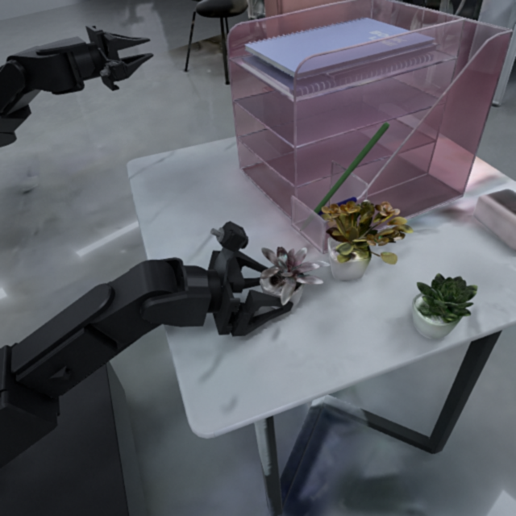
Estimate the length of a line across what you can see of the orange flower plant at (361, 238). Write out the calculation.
Real span ≈ 13.2 cm
Edges: (327, 244), (413, 231)
Span in the image = √((413 - 327)² + (244 - 231)²) = 87 px
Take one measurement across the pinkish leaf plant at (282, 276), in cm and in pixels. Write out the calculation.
Real span ≈ 7.8 cm
Edges: (260, 275), (320, 278)
Span in the image = √((320 - 260)² + (278 - 275)²) = 60 px
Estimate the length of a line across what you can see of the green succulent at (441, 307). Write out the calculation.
Real span ≈ 8.4 cm
Edges: (434, 339), (449, 276)
Span in the image = √((449 - 434)² + (339 - 276)²) = 65 px
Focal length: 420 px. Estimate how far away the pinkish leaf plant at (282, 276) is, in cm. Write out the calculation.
Depth = focal length × real span / span in the image = 420 × 7.8 / 60 = 54.6 cm
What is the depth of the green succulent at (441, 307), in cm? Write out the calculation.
Depth = focal length × real span / span in the image = 420 × 8.4 / 65 = 54.3 cm
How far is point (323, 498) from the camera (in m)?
1.105
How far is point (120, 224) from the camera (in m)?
2.062
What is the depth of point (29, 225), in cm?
210.8
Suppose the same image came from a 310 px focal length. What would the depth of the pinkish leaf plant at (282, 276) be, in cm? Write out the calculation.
Depth = focal length × real span / span in the image = 310 × 7.8 / 60 = 40.3 cm
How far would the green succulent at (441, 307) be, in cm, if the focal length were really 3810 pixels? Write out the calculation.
Depth = focal length × real span / span in the image = 3810 × 8.4 / 65 = 492.4 cm
